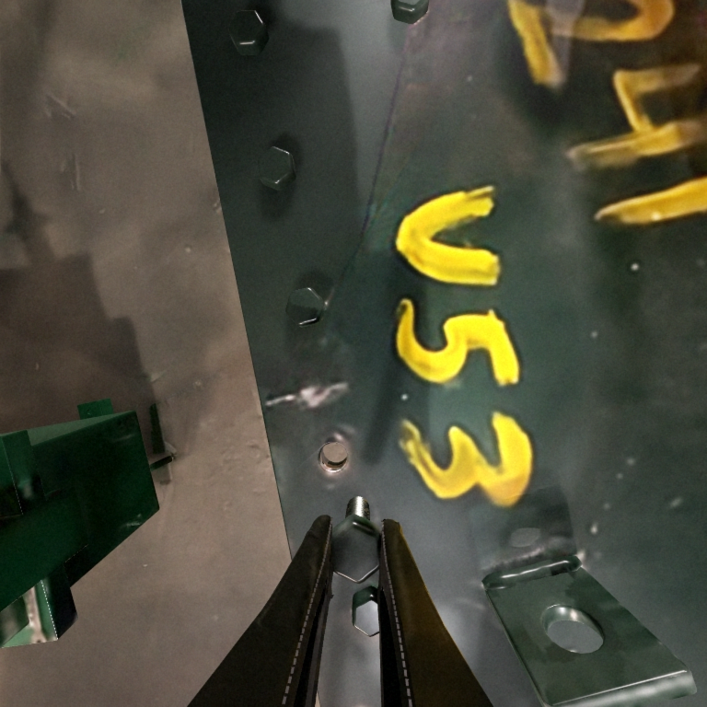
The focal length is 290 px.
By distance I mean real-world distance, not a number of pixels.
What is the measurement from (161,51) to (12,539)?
4.376 ft

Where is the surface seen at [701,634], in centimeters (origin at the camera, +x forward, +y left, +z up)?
(12.1, -14.4, -11.6)

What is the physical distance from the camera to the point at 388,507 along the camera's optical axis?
0.13 m

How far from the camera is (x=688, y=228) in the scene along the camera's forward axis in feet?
0.41

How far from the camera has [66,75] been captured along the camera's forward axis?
36.89 inches

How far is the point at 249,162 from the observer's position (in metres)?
0.14

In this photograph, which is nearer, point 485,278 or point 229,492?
point 485,278

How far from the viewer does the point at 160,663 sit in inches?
39.77

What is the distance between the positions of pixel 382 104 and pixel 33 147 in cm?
144.4

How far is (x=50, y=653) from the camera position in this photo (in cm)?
102.8

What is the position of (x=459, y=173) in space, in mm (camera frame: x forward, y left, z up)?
(132, -48, 81)

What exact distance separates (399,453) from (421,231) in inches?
3.92

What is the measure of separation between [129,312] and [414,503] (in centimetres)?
114.6

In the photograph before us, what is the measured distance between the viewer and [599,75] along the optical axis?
130mm

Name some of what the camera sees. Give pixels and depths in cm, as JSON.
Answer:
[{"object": "dark green bolt", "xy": [354, 550], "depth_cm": 8.6}]

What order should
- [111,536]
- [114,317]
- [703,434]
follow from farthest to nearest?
1. [114,317]
2. [111,536]
3. [703,434]

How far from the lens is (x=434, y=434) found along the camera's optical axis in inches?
5.07

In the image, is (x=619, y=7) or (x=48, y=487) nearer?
(x=619, y=7)
